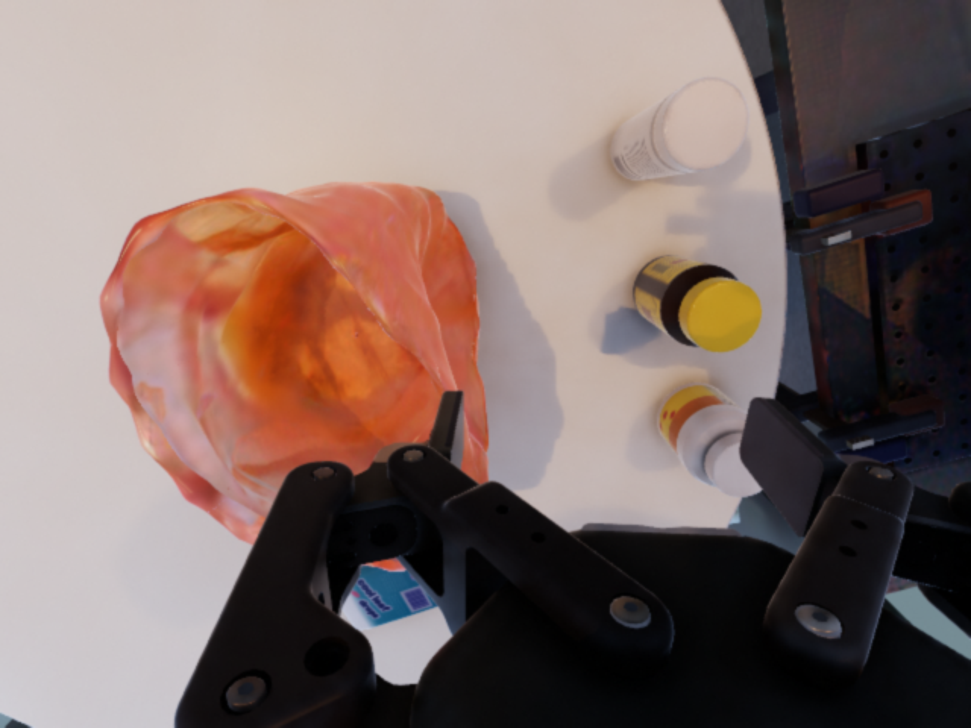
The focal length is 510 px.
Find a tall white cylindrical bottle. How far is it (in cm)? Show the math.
Location: (634, 141)
Endpoints: (637, 114), (651, 178)
Size in the image = sqrt((651 - 637)**2 + (178 - 114)**2) = 66 px
True size ~ 3.9 cm
Depth = focal length * true size / size in the image = 510 * 3.9 / 66 = 30.1 cm
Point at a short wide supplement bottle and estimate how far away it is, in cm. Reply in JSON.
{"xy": [680, 425], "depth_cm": 36.9}
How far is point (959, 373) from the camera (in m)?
0.452
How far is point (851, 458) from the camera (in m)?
0.124
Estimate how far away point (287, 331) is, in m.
0.390
